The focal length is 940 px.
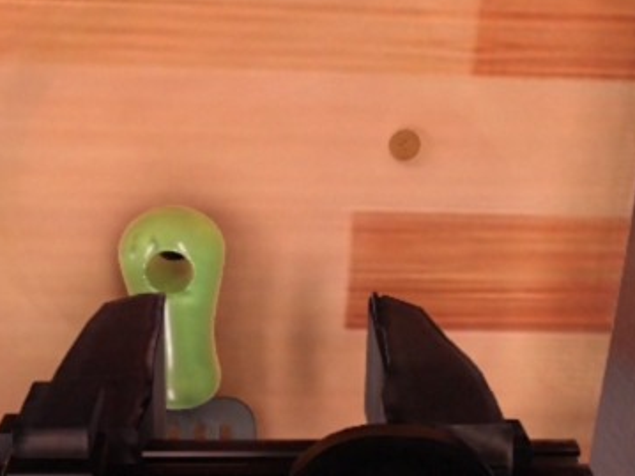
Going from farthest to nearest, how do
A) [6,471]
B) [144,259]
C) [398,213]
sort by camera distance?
[398,213] > [144,259] > [6,471]

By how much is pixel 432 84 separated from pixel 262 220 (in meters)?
0.048

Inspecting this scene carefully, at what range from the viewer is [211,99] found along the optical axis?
0.201 metres

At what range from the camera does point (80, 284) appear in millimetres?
214

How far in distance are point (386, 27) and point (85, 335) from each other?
0.090 metres

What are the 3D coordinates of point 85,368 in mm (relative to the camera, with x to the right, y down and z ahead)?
(-38, 21, 153)

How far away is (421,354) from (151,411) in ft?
0.147

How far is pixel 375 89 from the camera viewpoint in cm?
20.4

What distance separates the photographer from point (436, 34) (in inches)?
7.91

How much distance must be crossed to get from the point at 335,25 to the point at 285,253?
52 mm

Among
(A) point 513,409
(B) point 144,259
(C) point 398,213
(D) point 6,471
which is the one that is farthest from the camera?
(A) point 513,409

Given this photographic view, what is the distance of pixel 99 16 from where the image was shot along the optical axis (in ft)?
0.633

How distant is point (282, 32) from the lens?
19.8cm

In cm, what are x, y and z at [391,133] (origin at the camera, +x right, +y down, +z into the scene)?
(1.6, -2.3, 20.8)

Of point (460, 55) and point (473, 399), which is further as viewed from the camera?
point (460, 55)

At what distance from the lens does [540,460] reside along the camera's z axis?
0.147 meters

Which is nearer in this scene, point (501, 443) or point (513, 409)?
point (501, 443)

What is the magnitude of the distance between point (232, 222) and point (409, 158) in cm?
4.2

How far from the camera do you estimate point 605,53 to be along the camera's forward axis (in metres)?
0.206

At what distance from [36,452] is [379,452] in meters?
0.049

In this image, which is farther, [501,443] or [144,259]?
[144,259]

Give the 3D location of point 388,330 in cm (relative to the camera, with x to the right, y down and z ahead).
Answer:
(1.2, 1.6, 16.5)

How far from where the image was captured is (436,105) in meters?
0.206
